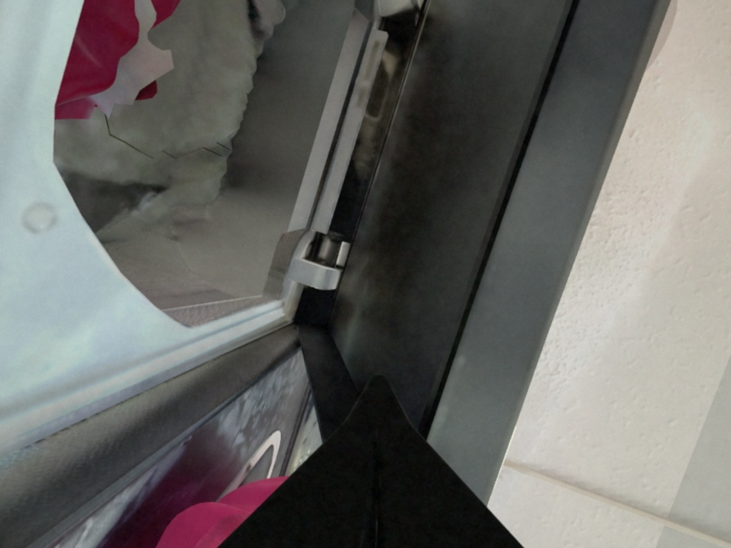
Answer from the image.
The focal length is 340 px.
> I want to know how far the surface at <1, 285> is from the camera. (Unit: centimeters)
9.9
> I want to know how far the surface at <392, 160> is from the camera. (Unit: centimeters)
30.2
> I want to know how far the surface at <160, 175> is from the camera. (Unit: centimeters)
45.5
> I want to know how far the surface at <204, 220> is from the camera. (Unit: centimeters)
47.6
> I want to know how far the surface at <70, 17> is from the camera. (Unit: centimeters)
9.3
